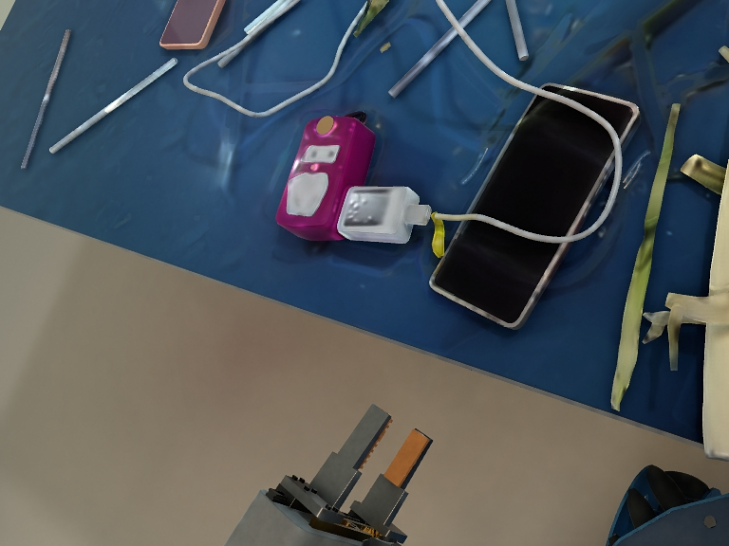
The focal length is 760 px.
**Estimate the camera's range to the magenta rounded box located at (325, 159).**
Around 60.3 cm.

**camera to the white charger located at (399, 207) distance pls**
Around 55.3 cm.

**Which of these two is further from the camera: the surface at (728, 114), the surface at (386, 135)?**
The surface at (386, 135).

**If you stretched a string from the surface at (558, 31) straight to the white charging cable located at (507, 77), how long would it be?**
Around 6.8 cm.

